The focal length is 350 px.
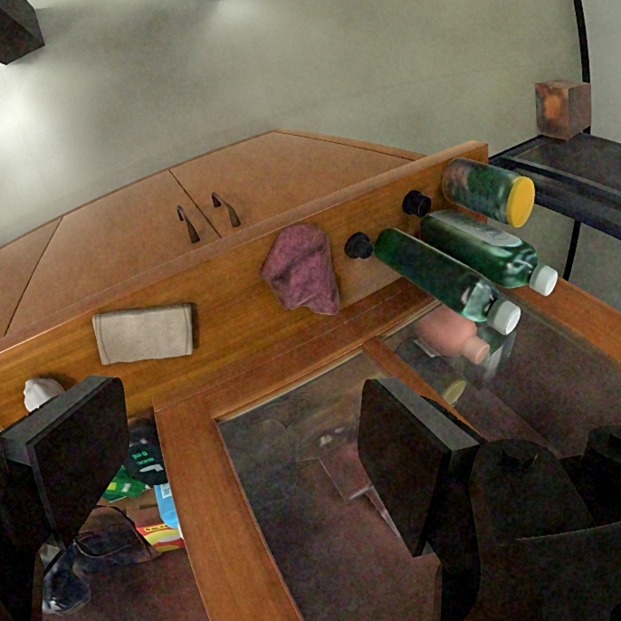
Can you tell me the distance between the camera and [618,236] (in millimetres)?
1105

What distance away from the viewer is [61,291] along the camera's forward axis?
1.442 feet

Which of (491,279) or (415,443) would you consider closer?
(415,443)

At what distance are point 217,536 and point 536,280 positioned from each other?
40.5cm

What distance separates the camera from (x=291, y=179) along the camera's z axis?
59.6 cm

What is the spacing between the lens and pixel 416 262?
374 millimetres

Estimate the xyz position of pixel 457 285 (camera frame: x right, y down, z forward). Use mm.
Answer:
(147, -21, 328)

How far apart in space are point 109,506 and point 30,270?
1.601ft

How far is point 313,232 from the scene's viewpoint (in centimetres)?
37.2

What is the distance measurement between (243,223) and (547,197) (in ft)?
5.360

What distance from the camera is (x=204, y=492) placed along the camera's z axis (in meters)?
0.291

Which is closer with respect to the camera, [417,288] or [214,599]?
[214,599]

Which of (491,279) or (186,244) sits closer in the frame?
(491,279)

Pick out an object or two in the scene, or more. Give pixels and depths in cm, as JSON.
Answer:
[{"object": "beige folded cloth", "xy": [145, 337], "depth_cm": 33.1}, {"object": "dusky pink rag", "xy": [298, 267], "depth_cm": 36.9}]

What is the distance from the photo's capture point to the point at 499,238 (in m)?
0.376

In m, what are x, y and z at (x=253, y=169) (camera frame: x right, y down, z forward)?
(-0.120, -0.303, 0.702)

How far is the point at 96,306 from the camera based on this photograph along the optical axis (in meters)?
0.306

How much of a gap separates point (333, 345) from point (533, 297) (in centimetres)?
27.2
